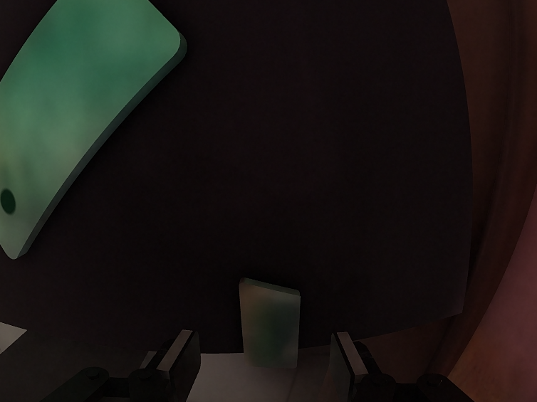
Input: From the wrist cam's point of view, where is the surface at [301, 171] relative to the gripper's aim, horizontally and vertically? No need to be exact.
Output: 2 cm to the right and 8 cm up
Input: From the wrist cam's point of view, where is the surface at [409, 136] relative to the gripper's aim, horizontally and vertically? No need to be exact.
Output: 7 cm to the right and 10 cm up
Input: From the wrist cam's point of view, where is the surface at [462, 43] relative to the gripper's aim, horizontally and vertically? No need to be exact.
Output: 15 cm to the right and 18 cm up
